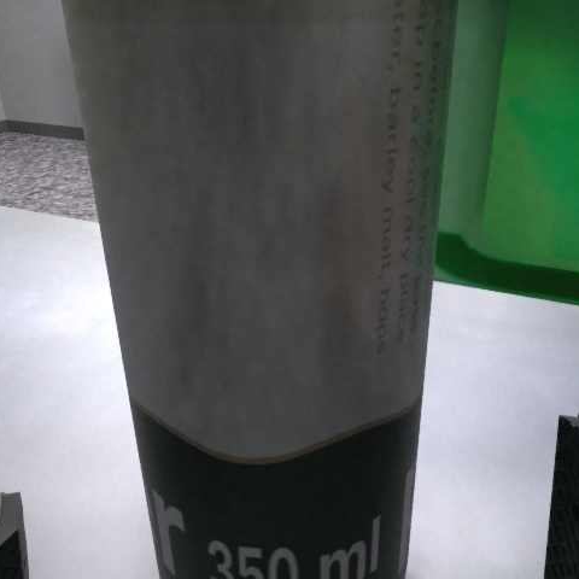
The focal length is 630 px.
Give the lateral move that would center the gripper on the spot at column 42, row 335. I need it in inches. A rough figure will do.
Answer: Left: 4 in
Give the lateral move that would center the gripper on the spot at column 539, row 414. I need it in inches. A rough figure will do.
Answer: Right: 3 in
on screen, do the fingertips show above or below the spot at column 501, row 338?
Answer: Below
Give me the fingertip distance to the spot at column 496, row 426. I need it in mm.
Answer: 101 mm
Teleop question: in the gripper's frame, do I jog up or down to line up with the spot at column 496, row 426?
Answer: Down
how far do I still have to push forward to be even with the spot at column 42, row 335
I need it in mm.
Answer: 131 mm
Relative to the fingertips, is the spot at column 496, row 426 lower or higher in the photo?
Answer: Higher
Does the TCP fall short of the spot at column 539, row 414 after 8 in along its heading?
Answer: No
